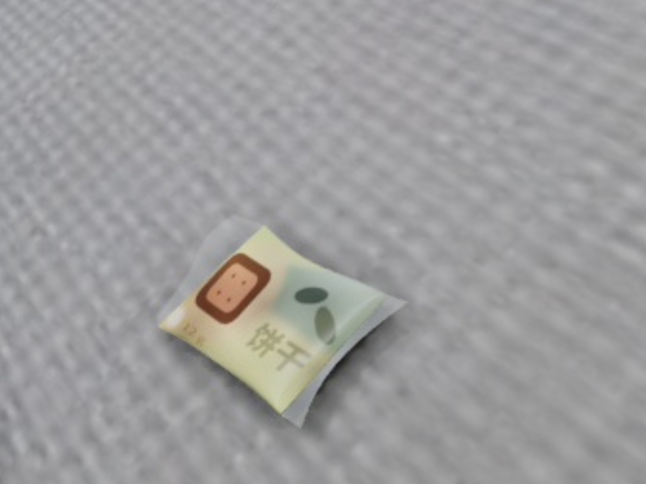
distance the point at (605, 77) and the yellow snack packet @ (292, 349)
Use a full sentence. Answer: Measured point to point, the point at (605, 77) and the yellow snack packet @ (292, 349) are 12.0 centimetres apart.
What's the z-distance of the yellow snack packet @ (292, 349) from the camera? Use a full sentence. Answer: The camera sees the yellow snack packet @ (292, 349) at a depth of 23.7 centimetres.
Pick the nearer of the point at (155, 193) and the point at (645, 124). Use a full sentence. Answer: Of the point at (155, 193) and the point at (645, 124), the lower depth value goes to the point at (645, 124).
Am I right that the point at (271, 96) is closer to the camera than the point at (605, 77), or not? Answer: no
